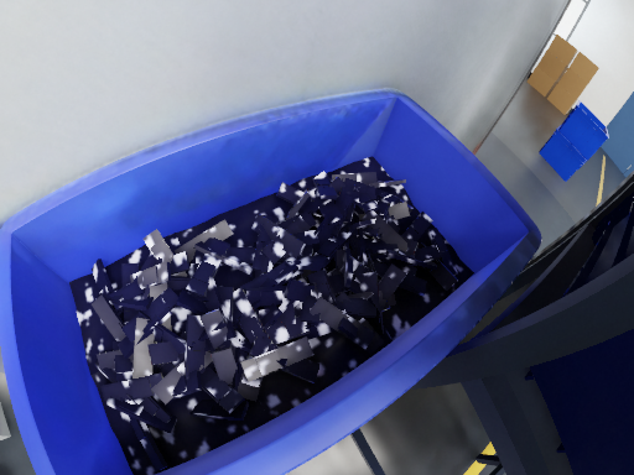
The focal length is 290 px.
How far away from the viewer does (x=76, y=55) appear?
0.13 m

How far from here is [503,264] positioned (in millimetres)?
235

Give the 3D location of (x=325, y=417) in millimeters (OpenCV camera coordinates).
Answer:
(5, 109, 151)

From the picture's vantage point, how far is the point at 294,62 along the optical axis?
10.20 inches

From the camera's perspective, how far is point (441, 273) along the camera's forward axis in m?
0.34

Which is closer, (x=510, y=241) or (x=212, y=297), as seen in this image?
(x=212, y=297)

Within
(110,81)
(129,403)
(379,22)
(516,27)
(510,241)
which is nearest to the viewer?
(110,81)

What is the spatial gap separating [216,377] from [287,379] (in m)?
0.07

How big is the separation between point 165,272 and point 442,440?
42.69 inches

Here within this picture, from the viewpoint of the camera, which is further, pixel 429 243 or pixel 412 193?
pixel 412 193

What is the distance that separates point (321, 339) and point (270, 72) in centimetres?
28.0

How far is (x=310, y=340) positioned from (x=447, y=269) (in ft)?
0.63

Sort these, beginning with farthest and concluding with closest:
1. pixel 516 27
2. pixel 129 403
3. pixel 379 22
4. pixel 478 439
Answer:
pixel 478 439
pixel 516 27
pixel 379 22
pixel 129 403

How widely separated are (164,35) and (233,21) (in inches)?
2.34

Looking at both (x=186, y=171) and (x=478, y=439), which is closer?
(x=186, y=171)

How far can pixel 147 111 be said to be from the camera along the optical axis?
0.694 feet

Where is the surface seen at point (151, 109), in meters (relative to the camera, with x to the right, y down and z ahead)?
(-0.148, -0.115, 0.212)

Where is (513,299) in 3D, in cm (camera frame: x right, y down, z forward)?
(54.8, 17.5, 66.5)

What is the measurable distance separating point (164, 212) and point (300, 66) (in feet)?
0.72

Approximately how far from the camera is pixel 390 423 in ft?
2.71

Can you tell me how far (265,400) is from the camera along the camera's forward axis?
25.4 cm

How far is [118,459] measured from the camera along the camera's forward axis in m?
0.17

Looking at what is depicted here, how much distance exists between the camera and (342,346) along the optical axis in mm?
287
